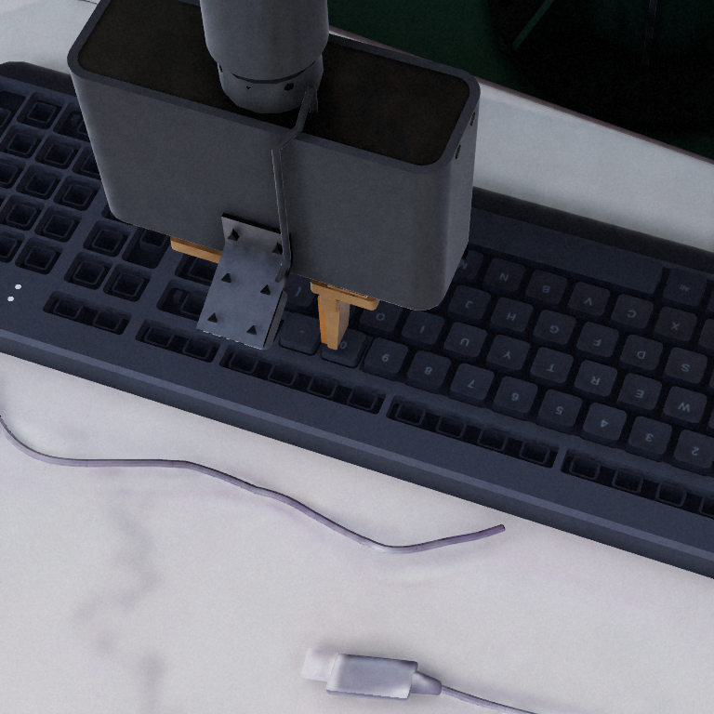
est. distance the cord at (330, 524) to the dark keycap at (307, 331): 0.09 m
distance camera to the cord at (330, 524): 0.73 m
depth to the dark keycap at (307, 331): 0.75 m
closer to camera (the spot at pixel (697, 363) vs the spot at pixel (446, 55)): the spot at pixel (697, 363)
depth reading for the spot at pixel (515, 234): 0.78 m
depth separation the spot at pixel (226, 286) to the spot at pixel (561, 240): 0.11 m
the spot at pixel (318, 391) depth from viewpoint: 0.75 m
